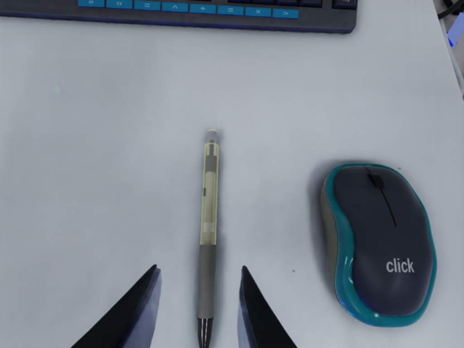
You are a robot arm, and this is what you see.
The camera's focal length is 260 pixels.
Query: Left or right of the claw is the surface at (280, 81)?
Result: right
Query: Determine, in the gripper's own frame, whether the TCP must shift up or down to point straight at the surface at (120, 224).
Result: down
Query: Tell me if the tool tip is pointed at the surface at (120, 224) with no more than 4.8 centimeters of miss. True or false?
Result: false
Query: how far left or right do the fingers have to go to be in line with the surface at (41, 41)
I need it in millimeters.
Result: left: 139 millimeters
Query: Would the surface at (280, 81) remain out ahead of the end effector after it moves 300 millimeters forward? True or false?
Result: false
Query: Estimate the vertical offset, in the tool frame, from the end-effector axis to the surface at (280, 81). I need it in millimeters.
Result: up: 56 millimeters
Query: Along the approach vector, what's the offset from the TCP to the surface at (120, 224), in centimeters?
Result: 6.5 centimeters
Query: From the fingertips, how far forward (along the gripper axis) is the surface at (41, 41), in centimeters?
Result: 16.3 centimeters
